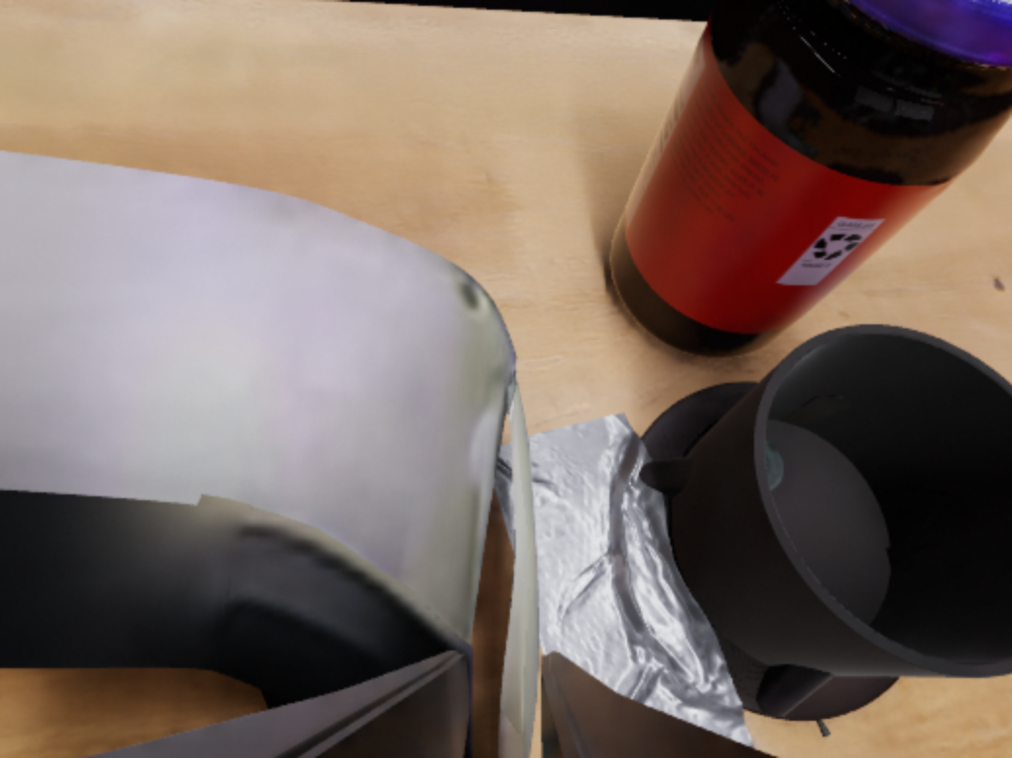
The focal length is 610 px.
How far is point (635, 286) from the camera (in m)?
0.20
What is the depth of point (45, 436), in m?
0.10
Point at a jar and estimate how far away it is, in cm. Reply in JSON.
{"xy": [704, 223], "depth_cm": 16.0}
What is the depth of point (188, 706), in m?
0.15
